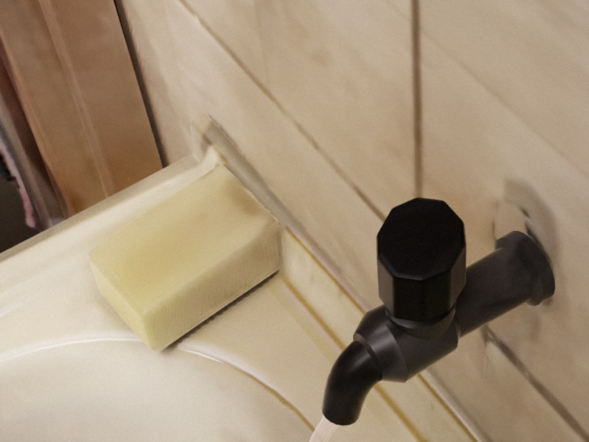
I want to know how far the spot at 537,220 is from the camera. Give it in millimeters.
roughly 395 mm
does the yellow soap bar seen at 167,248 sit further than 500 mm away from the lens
yes
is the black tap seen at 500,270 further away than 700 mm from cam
no
